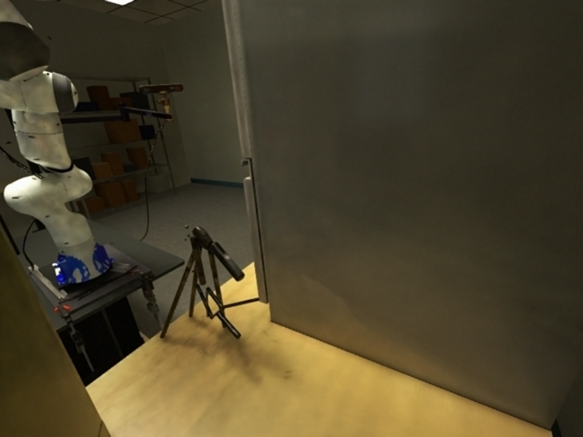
the black tripod at (202, 240) depth (from camera) (millimetres) ... 447
farther from camera (the spot at (123, 270) vs the spot at (199, 350)) ... spot at (123, 270)
point-to-point distance the spot at (282, 323)–the black tripod at (202, 240) (millimetres) ... 250
the spot at (127, 269) z distance from camera (millimetres) ... 1078
the spot at (282, 323) observed depth (millimetres) ... 558
